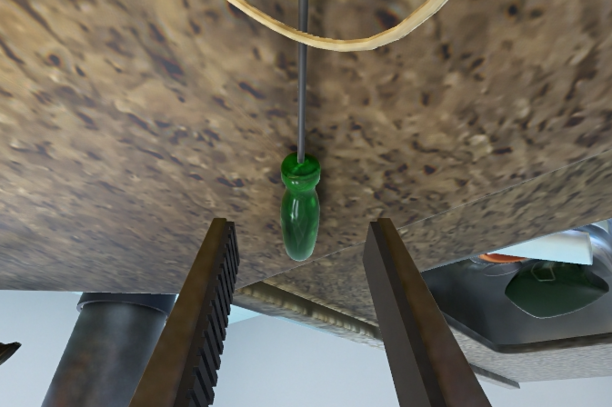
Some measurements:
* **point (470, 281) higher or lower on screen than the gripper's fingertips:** Lower
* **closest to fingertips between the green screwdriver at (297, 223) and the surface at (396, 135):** The green screwdriver at (297, 223)
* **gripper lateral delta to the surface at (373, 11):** Right by 24 millimeters
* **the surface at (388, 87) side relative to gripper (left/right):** Right
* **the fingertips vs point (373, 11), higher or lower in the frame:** Lower
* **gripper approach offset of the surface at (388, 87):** 44 millimeters
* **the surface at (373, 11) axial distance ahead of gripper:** 35 millimeters
